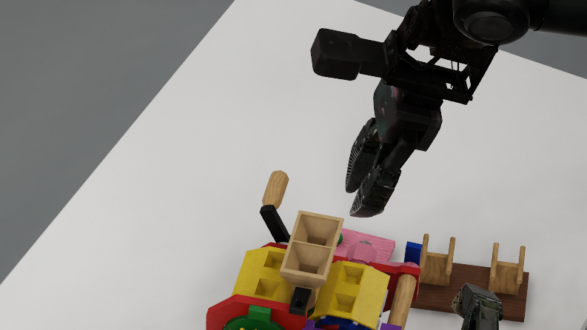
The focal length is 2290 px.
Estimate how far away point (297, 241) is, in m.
2.26
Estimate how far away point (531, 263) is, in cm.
259.0
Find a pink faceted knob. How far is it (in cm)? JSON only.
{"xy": [363, 257], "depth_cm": 234.7}
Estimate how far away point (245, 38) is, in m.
2.85
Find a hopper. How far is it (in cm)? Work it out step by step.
Pixel: (314, 258)
Opposite edges: (284, 256), (329, 269)
Size in the image = sqrt((329 - 284)**2 + (269 - 256)**2) = 47 px
Actual size ~ 4.7 cm
Depth = focal length * actual size / size in the image = 2290 * 4.7 / 47 = 229.0 cm
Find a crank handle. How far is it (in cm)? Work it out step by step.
Pixel: (272, 192)
Opposite edges: (274, 170), (275, 241)
Size in the image = sqrt((275 - 274)**2 + (241 - 170)**2) = 71 px
Actual size ~ 7.4 cm
Depth = focal length * actual size / size in the image = 2290 * 7.4 / 71 = 238.7 cm
